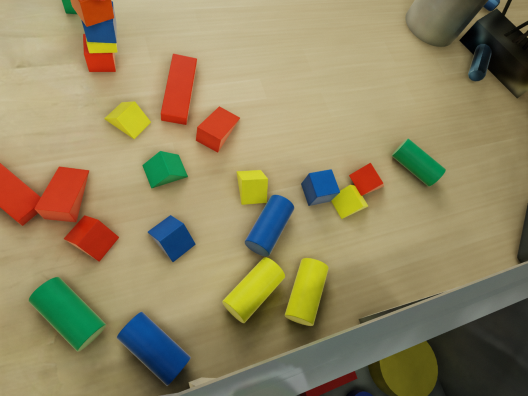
Camera-to-yellow cylinder near <299, 300> range? In centimeters, please. Roughly is fine. Leave out the unit.
36
Does a 6 cm opening suffice to grasp the yellow cylinder near <299, 300> across its width?
yes
How far should the jaws open to grab the red block near <362, 177>? In centimeters, please. Roughly is fine. Leave out the unit.
3
Sanity check: how long is the green cylinder block near <75, 331> really? In centimeters, please. Roughly is fine. Leave out the unit.
6
